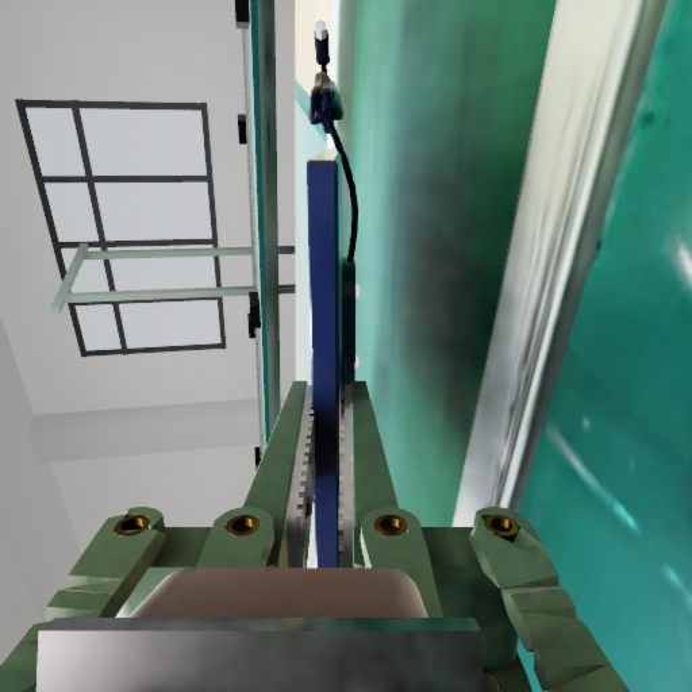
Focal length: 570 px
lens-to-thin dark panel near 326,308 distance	15 cm.
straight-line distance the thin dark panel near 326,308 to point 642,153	9 cm.
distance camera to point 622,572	16 cm.
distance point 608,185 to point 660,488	8 cm.
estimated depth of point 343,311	24 cm.
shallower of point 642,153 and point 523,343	Point 642,153.
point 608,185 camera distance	15 cm.
